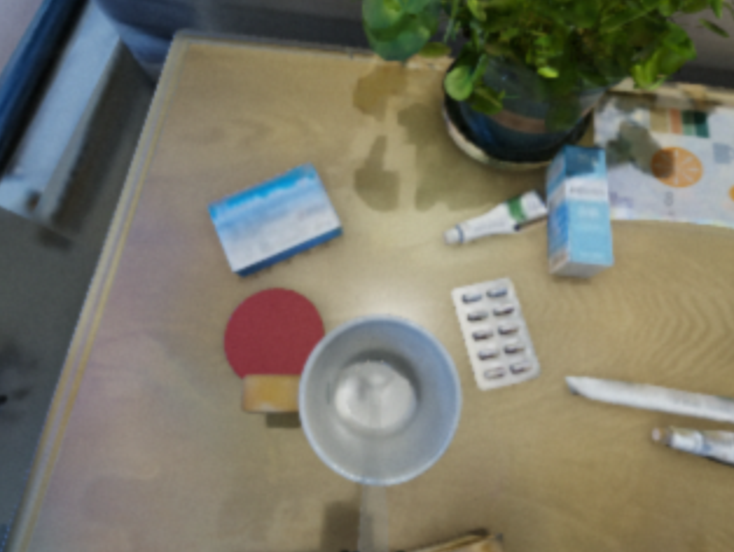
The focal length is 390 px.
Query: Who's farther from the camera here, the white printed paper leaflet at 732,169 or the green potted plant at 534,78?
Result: the white printed paper leaflet
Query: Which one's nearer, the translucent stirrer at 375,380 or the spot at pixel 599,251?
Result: the translucent stirrer at 375,380
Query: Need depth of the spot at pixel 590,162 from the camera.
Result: 34.4 cm
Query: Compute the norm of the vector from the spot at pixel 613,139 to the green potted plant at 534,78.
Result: 17.5 cm
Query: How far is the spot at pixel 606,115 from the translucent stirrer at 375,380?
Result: 37.1 cm
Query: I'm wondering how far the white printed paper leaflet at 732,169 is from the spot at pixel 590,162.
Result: 17.7 cm
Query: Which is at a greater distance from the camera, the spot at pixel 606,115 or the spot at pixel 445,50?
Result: the spot at pixel 606,115
